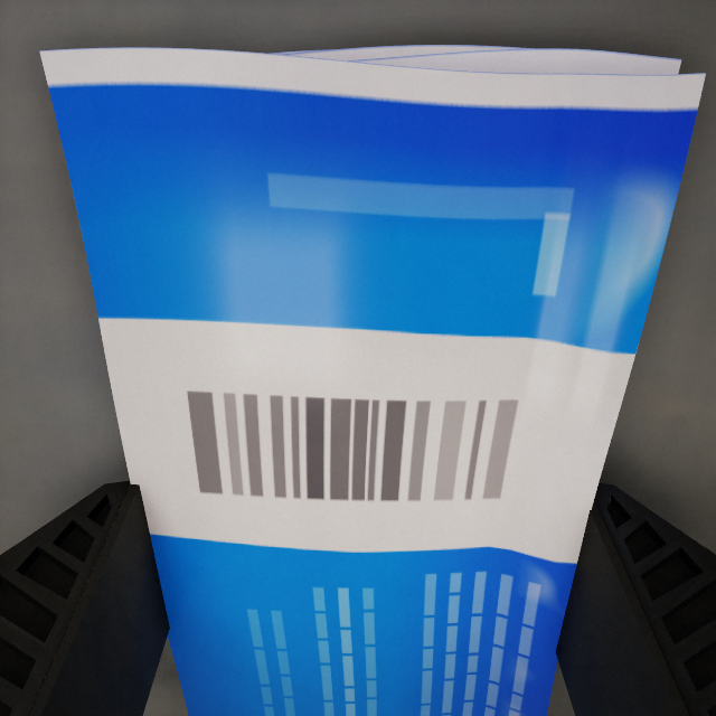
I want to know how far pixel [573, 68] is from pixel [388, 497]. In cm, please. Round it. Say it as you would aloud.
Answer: Five centimetres
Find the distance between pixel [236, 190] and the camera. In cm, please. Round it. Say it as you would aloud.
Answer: Six centimetres
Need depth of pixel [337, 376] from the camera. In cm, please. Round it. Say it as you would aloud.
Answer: Seven centimetres
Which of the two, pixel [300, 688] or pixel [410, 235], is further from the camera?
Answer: Pixel [300, 688]
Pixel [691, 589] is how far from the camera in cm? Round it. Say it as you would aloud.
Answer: Seven centimetres
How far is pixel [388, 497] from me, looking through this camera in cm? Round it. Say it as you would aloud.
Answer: Eight centimetres
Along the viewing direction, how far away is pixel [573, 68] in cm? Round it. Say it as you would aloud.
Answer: Eight centimetres
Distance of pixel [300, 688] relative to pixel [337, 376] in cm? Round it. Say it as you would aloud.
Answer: Six centimetres
